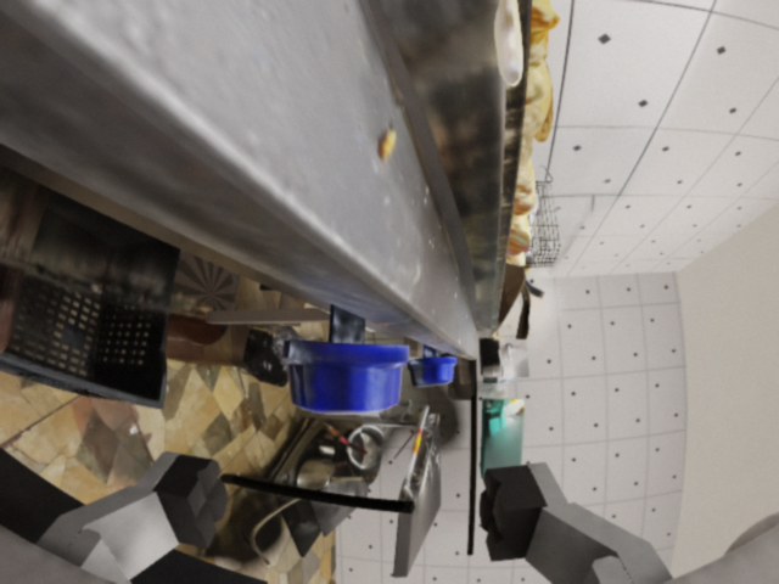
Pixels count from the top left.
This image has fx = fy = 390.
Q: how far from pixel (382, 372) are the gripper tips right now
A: About 44 mm straight-line.
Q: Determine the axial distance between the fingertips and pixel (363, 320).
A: Pixel (363, 320): 59 mm.
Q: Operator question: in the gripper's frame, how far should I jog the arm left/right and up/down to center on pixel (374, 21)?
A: To line the gripper up with pixel (374, 21) in its own frame, it should move 7 mm to the right and 107 mm up.
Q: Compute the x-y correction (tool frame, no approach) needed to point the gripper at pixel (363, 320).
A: Shift 1 mm to the right and 24 mm up.
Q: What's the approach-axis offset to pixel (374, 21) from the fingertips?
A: 6 mm or so.
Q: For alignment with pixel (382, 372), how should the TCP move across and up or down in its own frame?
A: The in-plane displacement from the gripper axis to pixel (382, 372) amounts to 8 mm to the right and 12 mm up.
